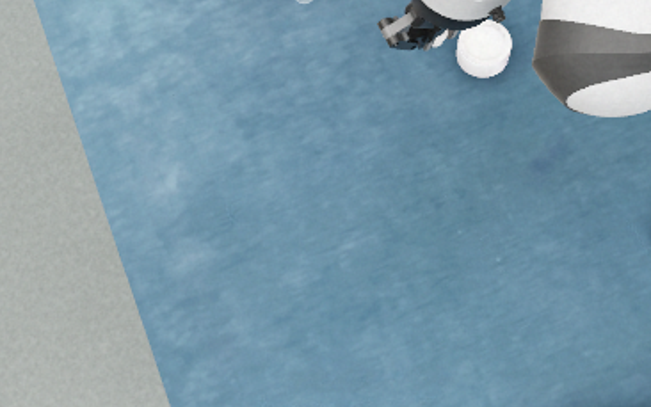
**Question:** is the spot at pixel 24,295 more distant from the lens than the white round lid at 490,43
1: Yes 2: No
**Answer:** 1

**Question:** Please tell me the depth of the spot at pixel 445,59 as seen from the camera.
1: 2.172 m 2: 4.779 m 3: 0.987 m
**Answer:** 3

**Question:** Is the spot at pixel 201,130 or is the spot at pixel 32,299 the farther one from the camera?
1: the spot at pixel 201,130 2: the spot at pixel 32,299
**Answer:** 2

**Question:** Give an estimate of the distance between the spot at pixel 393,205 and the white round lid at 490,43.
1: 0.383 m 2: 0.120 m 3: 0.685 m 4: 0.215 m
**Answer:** 4

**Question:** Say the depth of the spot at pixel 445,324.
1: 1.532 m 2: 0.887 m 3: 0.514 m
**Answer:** 2

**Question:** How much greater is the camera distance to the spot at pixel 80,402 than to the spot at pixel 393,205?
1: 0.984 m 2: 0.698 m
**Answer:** 2

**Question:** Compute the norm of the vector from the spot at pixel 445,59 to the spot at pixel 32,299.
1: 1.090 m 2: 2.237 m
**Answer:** 1

